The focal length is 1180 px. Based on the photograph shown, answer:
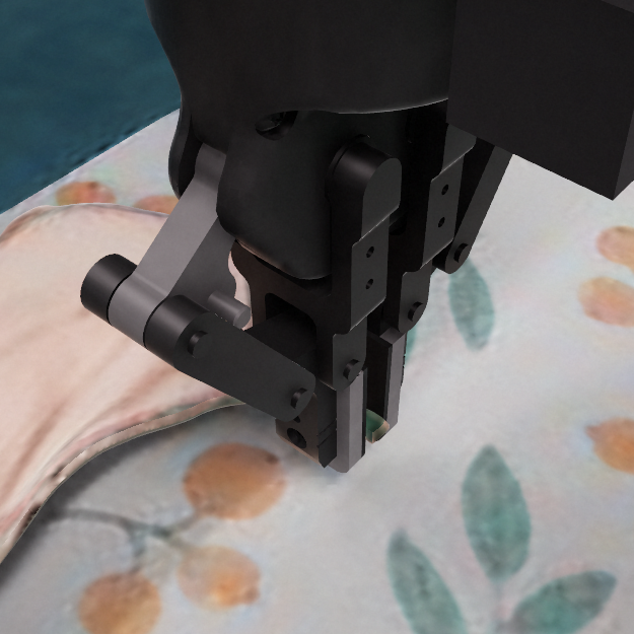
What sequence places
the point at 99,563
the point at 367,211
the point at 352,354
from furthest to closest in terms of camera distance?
1. the point at 99,563
2. the point at 352,354
3. the point at 367,211

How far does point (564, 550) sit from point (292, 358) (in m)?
0.107

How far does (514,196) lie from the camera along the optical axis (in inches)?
16.46

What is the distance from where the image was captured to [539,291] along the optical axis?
0.384 m

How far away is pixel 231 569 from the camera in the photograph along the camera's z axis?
0.310 meters

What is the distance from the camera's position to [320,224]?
22.7 centimetres

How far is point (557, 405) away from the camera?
0.350 metres

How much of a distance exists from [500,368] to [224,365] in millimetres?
156

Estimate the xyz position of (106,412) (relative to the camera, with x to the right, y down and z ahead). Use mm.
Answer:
(-55, 25, 305)

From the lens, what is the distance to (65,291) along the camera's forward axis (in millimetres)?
347

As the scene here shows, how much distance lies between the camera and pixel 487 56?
14.4 cm

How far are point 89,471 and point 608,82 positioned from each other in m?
0.232

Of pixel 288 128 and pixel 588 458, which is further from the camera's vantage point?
pixel 588 458

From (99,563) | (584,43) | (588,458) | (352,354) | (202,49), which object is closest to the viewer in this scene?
(584,43)

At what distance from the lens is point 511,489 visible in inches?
12.91

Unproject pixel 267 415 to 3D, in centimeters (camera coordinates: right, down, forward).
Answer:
(-1.5, 2.9, 34.7)

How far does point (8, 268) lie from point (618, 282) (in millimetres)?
194

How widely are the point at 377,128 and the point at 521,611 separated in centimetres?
14.0

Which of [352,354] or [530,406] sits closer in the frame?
[352,354]

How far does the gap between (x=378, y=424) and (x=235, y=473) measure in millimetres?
55

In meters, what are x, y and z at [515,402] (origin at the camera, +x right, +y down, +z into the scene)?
(0.059, 0.025, 0.350)

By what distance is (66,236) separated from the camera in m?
0.364

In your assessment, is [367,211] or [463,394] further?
[463,394]
